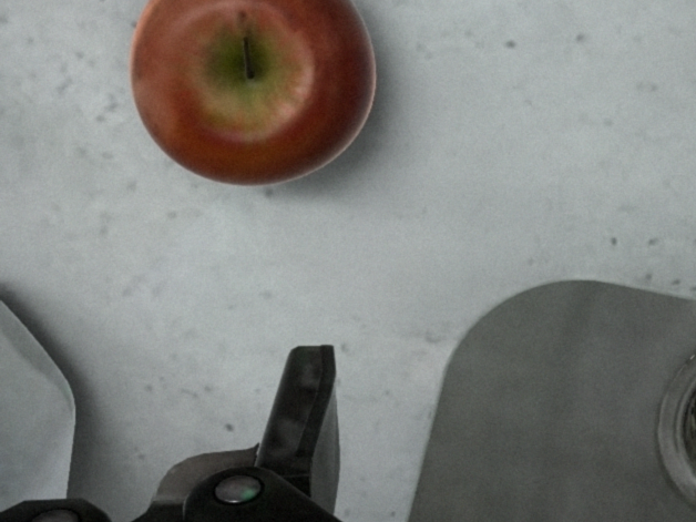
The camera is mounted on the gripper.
1. Left or right of the gripper: the red apple at (243, 113)?
left
2. For a student exercise: find the displacement, in the gripper frame, from the fingertips to the surface at (468, 401). Use cm. Number only. Count left and down and forward as positive.
0.6, 16.7, 30.1
3. How far past the fingertips, in the pointing direction, is the red apple at (243, 113)? Use cm. Number only.
9.7
